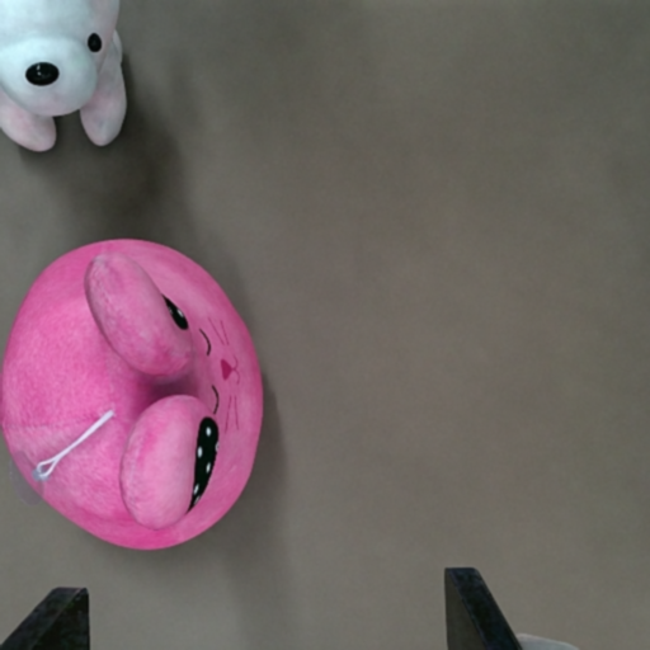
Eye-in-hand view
the pink toy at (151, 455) vertical displacement from end effector boresight, wrist camera (centimeters; use signs: + is down): -1
end effector aim correction toward the surface at (498, 249) (centimeters; count right and down as positive): 17, -12
lateral gap from the jaws to the pink toy (centimeters; positive means right): -6
the surface at (99, 599) L/R of the jaws: left
left/right shift for the surface at (37, 429) (centimeters; use signs: + is right): -13
the pink toy range from camera (centimeters): 25
